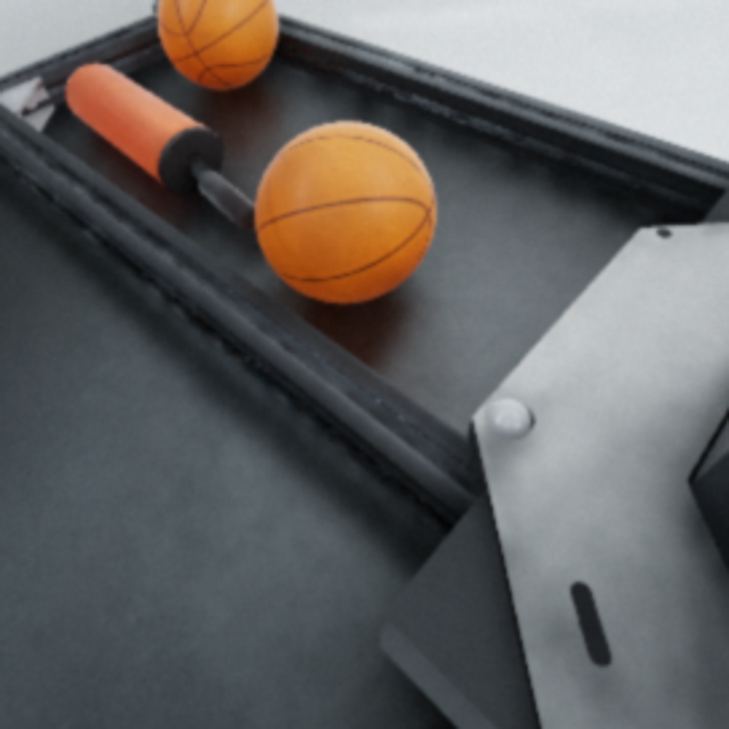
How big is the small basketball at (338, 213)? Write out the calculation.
Actual span ≈ 6.0 cm
Endpoints: (255, 213), (436, 213)
Apparent span = 436 - 255 = 181 px
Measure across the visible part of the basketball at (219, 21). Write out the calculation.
Actual span ≈ 6.4 cm
Endpoints: (158, 21), (278, 21)
Apparent span = 278 - 158 = 120 px
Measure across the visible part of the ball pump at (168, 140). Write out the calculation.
Actual span ≈ 3.1 cm
Endpoints: (150, 171), (184, 115)
Apparent span = √((184 - 150)² + (171 - 115)²) = 66 px
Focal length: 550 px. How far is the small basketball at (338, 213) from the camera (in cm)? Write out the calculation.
Depth = focal length × actual span / apparent span = 550 × 6.0 / 181 = 18.2 cm
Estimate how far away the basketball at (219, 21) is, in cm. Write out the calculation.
Depth = focal length × actual span / apparent span = 550 × 6.4 / 120 = 29.3 cm
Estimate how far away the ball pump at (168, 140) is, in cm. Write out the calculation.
Depth = focal length × actual span / apparent span = 550 × 3.1 / 66 = 25.8 cm
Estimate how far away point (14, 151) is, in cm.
26.5
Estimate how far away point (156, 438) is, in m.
0.181
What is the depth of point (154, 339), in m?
0.209
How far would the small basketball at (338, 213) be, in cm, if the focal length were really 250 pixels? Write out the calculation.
Depth = focal length × actual span / apparent span = 250 × 6.0 / 181 = 8.3 cm
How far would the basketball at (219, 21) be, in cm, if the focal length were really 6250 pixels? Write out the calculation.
Depth = focal length × actual span / apparent span = 6250 × 6.4 / 120 = 333.3 cm
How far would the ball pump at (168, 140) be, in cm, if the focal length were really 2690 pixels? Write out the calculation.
Depth = focal length × actual span / apparent span = 2690 × 3.1 / 66 = 126.3 cm
